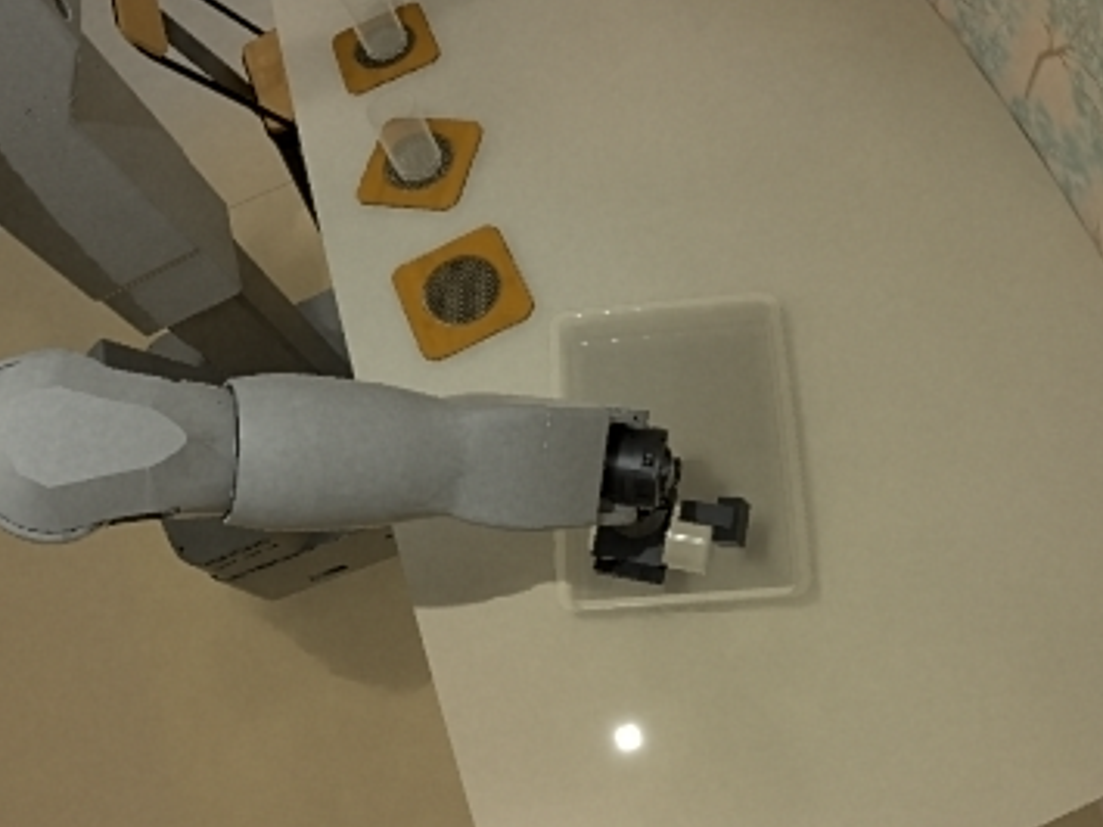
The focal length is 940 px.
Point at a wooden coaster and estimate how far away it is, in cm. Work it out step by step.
Position in the image: (442, 318)
Edge pixels: (407, 320), (515, 266)
Span in the image = sqrt((515 - 407)**2 + (320 - 266)**2) = 121 px
Real span ~ 14.4 cm
Depth = focal length * real span / span in the image = 940 * 14.4 / 121 = 111.9 cm
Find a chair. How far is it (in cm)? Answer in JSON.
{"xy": [138, 23], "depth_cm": 131.8}
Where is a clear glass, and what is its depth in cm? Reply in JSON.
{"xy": [414, 157], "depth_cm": 111.4}
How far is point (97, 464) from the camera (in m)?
0.503
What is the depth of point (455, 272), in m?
1.112
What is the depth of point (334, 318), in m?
1.743
